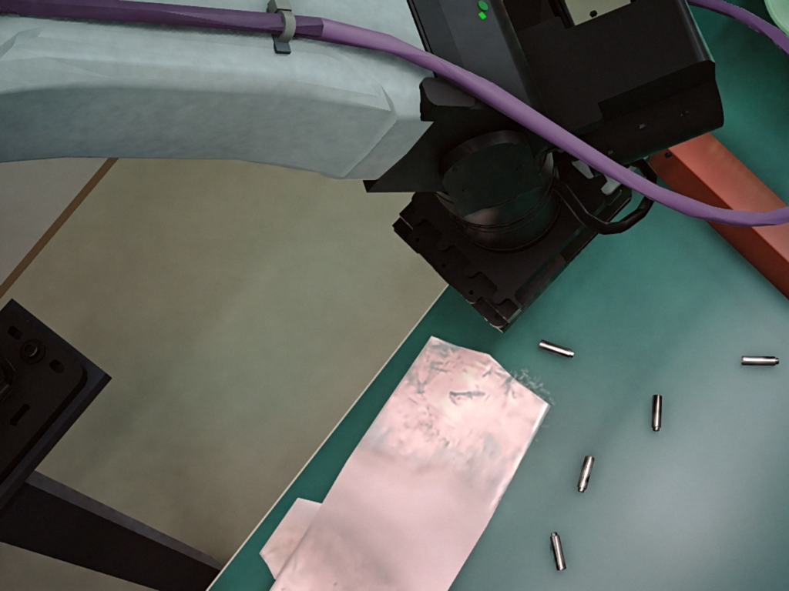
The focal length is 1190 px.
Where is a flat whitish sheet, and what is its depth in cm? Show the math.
Location: (390, 531)
Endpoints: (353, 451), (472, 549)
Apparent size = sqrt((472 - 353)^2 + (549 - 451)^2) = 154 px
Physical size ≈ 9.0 cm
Distance = focal length * physical size / apparent size = 1190 * 9.0 / 154 = 69.5 cm
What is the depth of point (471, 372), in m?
0.71
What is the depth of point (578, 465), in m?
0.69
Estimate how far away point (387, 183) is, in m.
0.44
